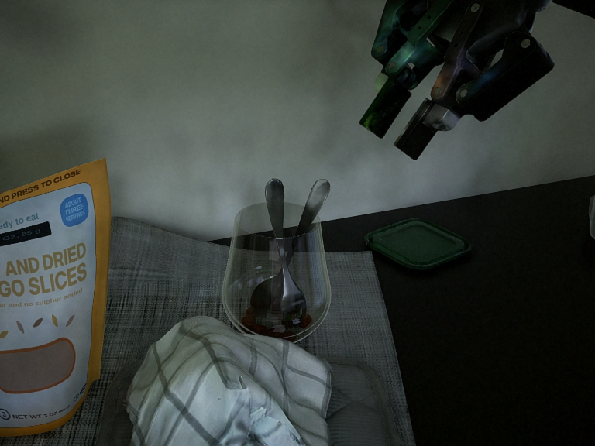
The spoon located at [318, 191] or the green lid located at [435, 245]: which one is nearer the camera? Closer: the spoon
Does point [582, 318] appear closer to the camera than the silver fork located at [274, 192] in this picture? No.
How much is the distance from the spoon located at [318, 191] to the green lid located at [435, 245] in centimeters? Approximately 28.2 cm.
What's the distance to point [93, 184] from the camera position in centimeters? Maybe 61.8 cm.
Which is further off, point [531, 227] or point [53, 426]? I'd go with point [531, 227].
